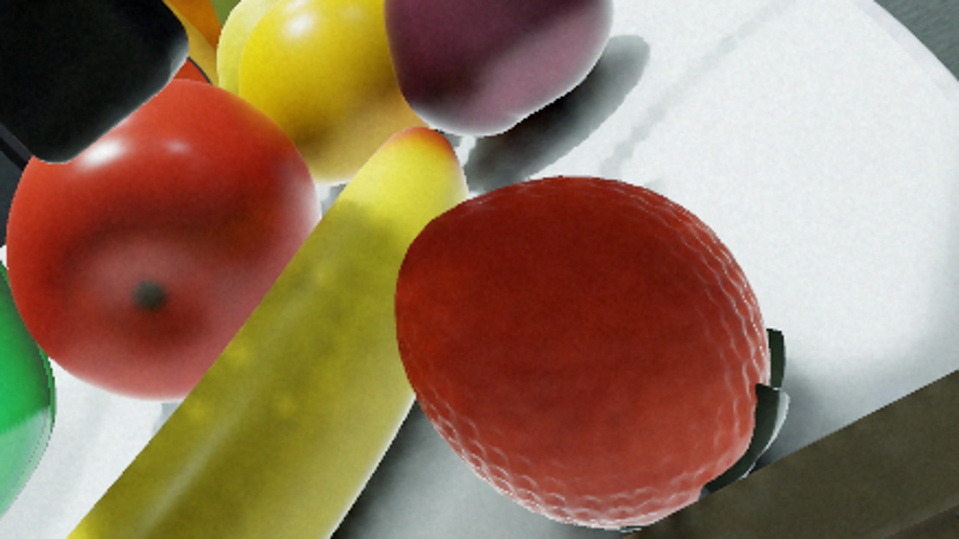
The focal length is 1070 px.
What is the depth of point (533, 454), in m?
0.12
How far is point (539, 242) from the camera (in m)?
0.12
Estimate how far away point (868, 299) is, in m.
0.14
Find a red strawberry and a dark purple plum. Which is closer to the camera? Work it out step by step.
Red strawberry: pixel (552, 353), depth ≈ 11.5 cm
Dark purple plum: pixel (502, 14), depth ≈ 22.7 cm
Compare the depths: 11.5 < 22.7
Closer to the camera: red strawberry
